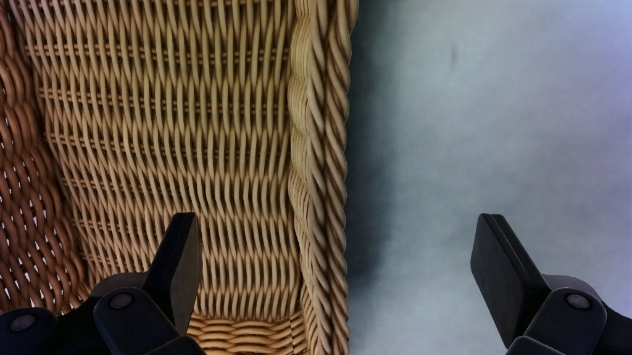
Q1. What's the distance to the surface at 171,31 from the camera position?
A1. Approx. 21.6 centimetres

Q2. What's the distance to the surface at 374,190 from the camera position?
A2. Approx. 25.9 centimetres

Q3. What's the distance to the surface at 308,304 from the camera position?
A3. Approx. 27.0 centimetres

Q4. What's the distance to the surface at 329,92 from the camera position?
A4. Approx. 17.6 centimetres

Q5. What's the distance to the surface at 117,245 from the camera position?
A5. Approx. 28.3 centimetres

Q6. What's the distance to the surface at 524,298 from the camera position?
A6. Approx. 11.2 centimetres

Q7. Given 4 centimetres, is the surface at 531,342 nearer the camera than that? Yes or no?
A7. No

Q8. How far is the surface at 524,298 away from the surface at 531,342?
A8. Approx. 2.6 centimetres

